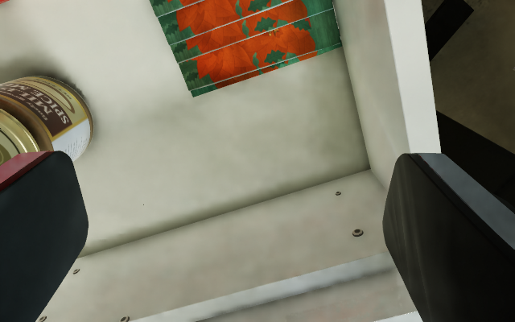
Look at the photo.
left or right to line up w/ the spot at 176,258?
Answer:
left
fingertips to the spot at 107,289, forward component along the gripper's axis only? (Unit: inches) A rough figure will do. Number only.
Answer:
6
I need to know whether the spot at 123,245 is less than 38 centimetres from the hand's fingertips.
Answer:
Yes.
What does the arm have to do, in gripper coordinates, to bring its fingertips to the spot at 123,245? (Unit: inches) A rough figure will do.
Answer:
5 left / 8 down / 8 forward
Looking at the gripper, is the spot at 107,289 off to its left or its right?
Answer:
left
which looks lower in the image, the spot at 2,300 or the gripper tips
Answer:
The spot at 2,300.
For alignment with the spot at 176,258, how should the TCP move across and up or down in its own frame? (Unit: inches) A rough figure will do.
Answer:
3 left / 7 down
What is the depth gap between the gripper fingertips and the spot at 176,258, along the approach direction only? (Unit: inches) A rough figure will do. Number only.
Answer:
6
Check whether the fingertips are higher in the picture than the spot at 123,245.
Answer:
Yes.
